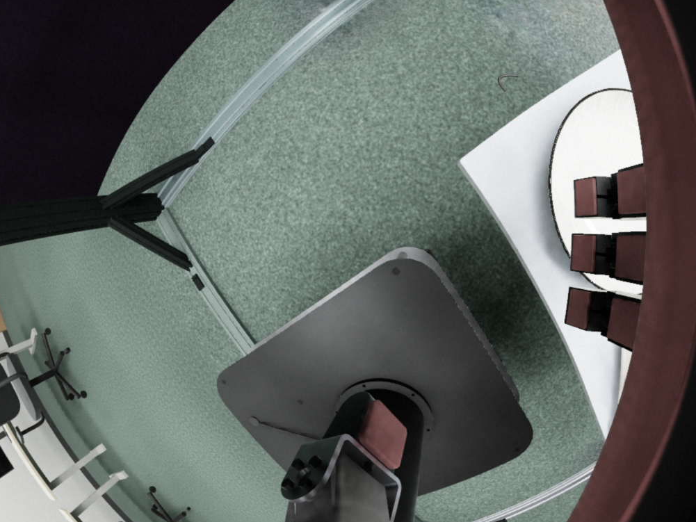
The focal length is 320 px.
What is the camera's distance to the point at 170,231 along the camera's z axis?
3.614 feet

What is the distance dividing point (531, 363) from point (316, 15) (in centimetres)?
135.3

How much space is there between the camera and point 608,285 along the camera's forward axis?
206mm

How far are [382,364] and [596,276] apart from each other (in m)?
0.423

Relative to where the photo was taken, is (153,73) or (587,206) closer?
(587,206)

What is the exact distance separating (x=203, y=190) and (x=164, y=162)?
25.0 centimetres

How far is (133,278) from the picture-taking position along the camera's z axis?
1.240 meters

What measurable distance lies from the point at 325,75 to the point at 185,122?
1.884ft

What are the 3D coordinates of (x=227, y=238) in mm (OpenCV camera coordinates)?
(-427, -81, 1059)

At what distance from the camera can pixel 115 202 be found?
2.748 ft

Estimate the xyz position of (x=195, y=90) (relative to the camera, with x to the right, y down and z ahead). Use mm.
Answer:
(-582, -650, 987)

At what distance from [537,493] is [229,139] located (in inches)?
75.30

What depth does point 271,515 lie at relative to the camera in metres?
1.367

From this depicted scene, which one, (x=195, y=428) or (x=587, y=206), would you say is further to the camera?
(x=195, y=428)

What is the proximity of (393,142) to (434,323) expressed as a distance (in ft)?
1.848

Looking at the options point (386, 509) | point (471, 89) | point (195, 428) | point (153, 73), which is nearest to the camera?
point (386, 509)

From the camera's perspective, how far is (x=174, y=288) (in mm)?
1172

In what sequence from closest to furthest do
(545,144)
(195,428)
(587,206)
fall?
(587,206), (545,144), (195,428)

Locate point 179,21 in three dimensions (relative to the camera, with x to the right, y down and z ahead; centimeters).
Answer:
(-62.0, -87.5, 80.4)

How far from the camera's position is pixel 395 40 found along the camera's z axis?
0.795 meters

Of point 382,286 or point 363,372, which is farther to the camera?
point 363,372

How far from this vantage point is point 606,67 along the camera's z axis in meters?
0.190

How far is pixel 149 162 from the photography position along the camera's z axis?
109.8 cm
